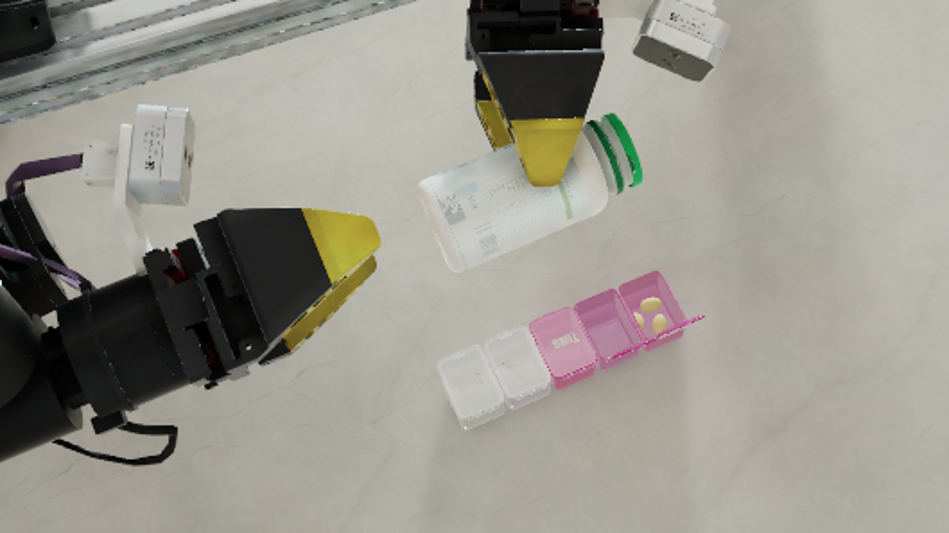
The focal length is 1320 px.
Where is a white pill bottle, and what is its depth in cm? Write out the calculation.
Location: (506, 209)
Endpoints: (432, 230), (633, 145)
Apparent size = sqrt((633 - 432)**2 + (230 - 145)**2) = 218 px
Physical size ~ 10.7 cm
Depth = focal length * physical size / apparent size = 1320 * 10.7 / 218 = 64.8 cm
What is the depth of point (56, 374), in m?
0.586
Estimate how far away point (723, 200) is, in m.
0.827
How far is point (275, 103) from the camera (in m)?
0.870
